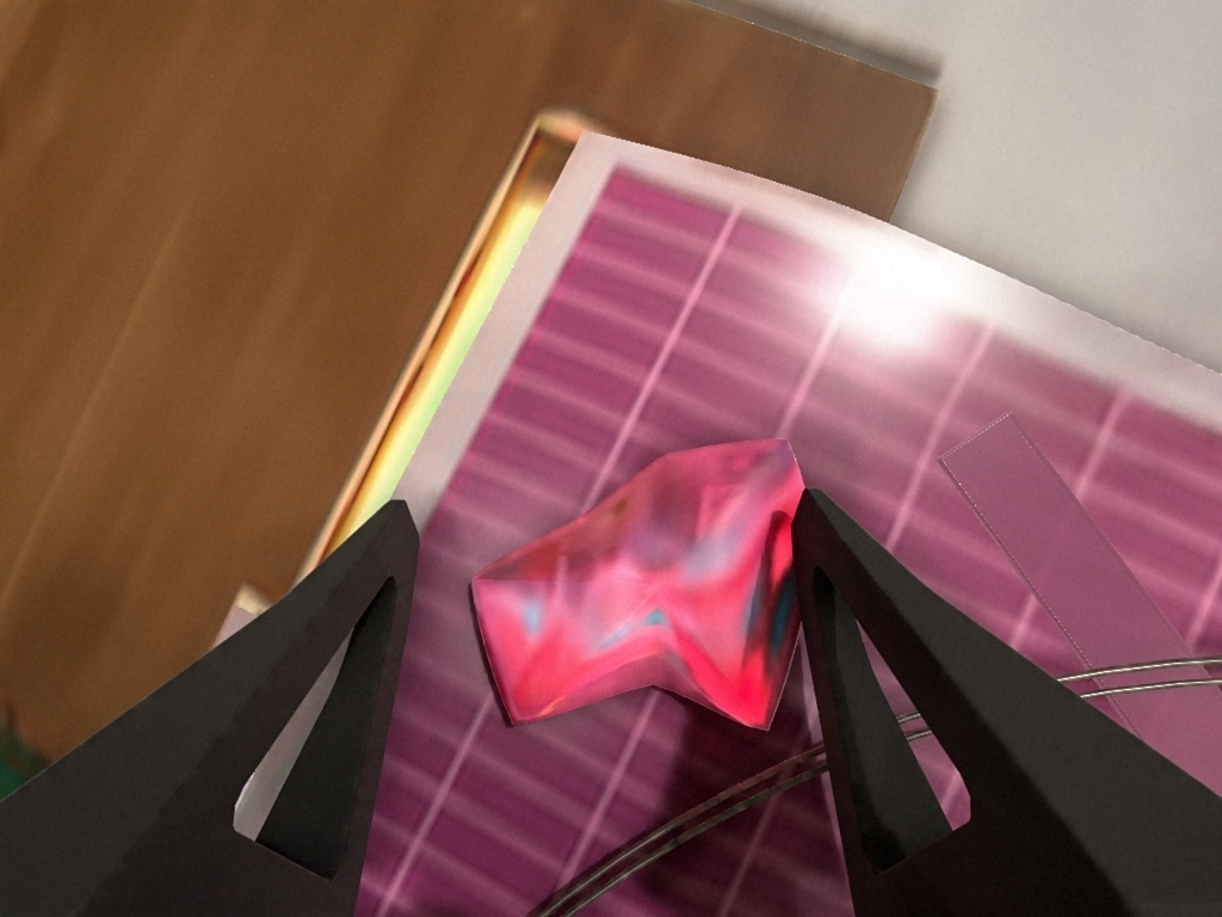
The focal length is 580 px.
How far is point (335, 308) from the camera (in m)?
0.140
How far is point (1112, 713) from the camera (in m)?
0.120
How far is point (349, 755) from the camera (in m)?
0.100
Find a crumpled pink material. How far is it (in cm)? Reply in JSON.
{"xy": [684, 536], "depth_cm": 11.7}
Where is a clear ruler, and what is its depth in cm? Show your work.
Pixel: (1102, 607)
Endpoints: (1027, 586), (1101, 531)
Span in pixels = √((1101 - 1027)² + (586 - 531)²) = 92 px
True span ≈ 1.9 cm
Distance = focal length × true span / span in pixels = 580 × 1.9 / 92 = 12.0 cm
